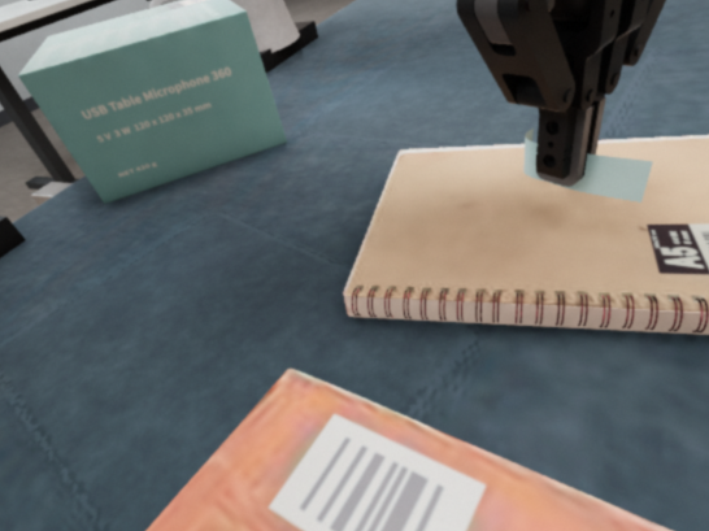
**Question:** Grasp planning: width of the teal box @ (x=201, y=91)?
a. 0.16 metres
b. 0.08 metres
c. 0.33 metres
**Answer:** a.

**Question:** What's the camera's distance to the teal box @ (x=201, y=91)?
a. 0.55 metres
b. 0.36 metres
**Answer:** b.

